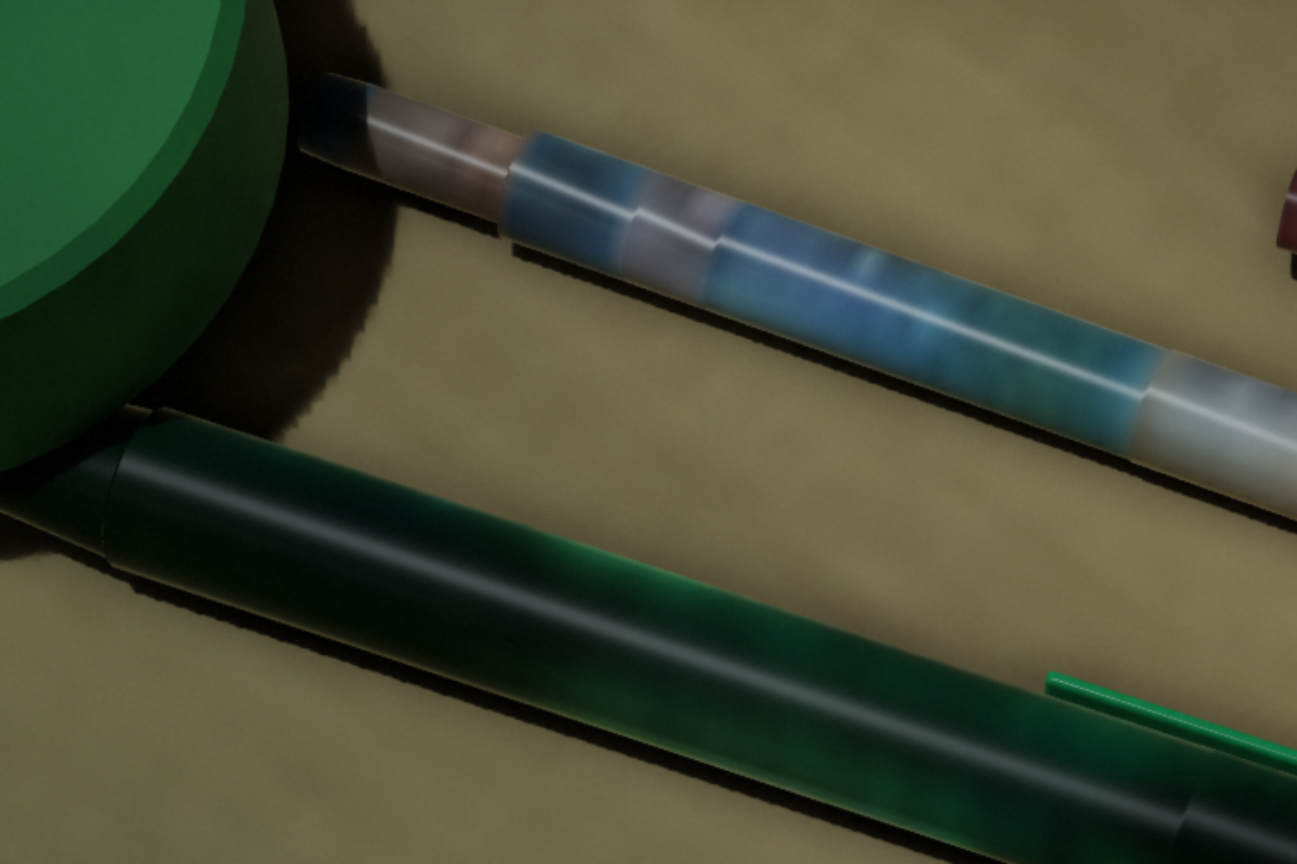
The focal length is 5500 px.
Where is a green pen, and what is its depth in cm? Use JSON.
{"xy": [1255, 841], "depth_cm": 37.7}
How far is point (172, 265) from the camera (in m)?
0.38
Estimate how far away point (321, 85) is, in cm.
40.7
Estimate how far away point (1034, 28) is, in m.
0.42
